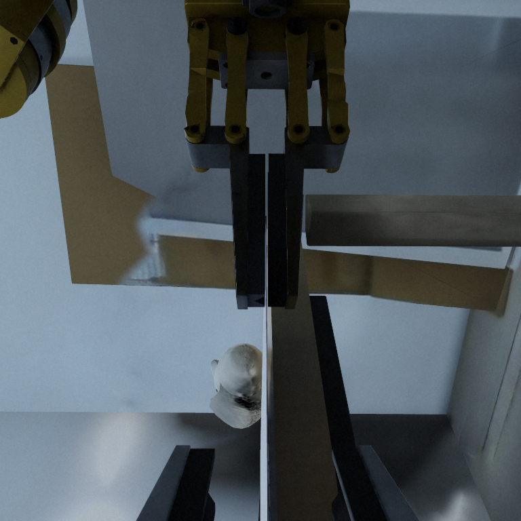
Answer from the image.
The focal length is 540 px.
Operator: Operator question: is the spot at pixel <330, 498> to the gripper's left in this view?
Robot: No
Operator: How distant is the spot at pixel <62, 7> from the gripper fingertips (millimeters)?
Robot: Around 446 mm
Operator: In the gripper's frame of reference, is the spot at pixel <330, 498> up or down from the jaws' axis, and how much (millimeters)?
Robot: 32 mm down
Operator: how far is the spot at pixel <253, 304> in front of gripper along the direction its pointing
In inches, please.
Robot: Around 3.0 in
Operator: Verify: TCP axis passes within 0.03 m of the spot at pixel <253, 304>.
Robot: No
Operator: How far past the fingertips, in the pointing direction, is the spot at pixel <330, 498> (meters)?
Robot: Around 0.049 m
